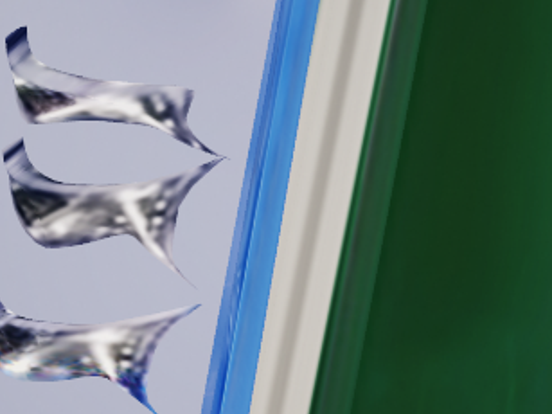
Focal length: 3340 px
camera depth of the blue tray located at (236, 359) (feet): 5.3
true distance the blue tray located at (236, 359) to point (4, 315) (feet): 0.4
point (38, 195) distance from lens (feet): 5.5
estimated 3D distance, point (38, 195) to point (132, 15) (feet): 0.4
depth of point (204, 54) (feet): 5.6
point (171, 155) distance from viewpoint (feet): 5.6
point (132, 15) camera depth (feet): 5.6
